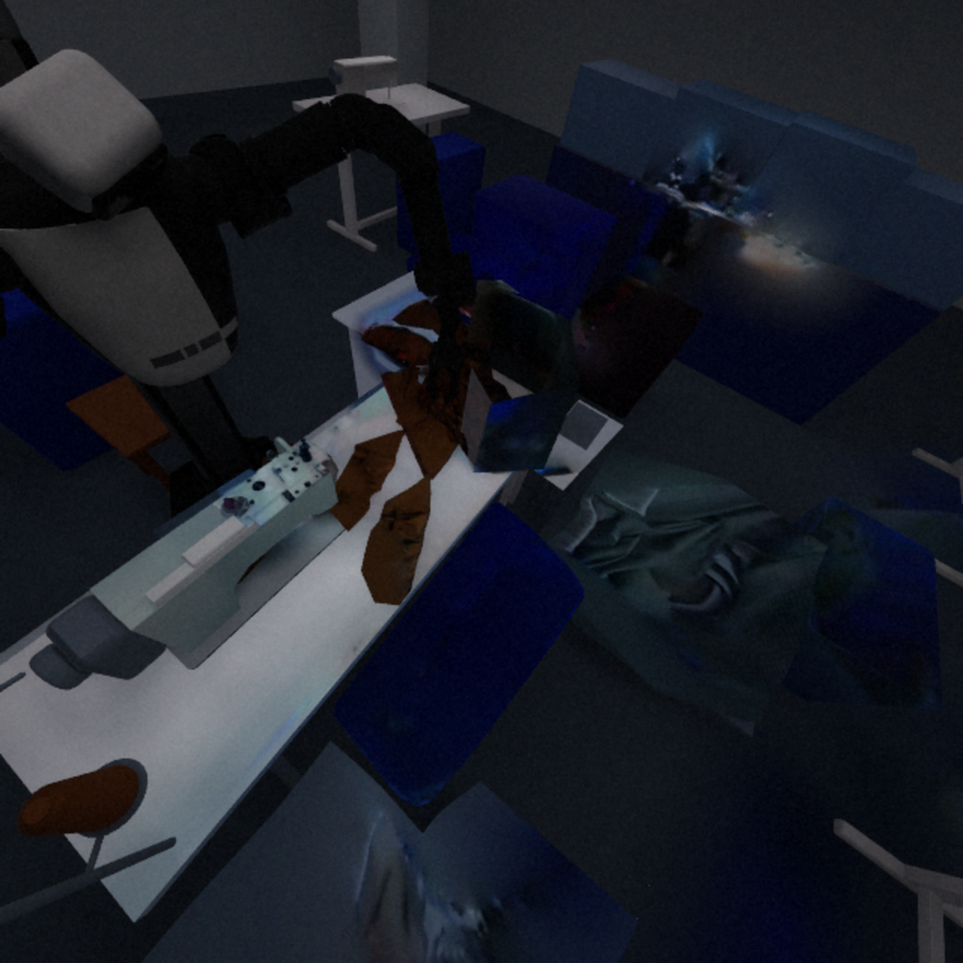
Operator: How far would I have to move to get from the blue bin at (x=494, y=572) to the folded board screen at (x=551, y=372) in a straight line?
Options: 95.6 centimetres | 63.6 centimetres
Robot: 63.6 centimetres
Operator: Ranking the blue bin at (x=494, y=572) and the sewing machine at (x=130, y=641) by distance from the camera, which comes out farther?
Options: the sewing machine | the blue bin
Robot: the blue bin
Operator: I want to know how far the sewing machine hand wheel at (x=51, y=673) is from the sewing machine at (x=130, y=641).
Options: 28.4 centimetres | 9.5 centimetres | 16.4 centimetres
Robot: 9.5 centimetres
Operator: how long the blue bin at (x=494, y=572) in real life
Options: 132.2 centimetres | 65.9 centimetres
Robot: 65.9 centimetres
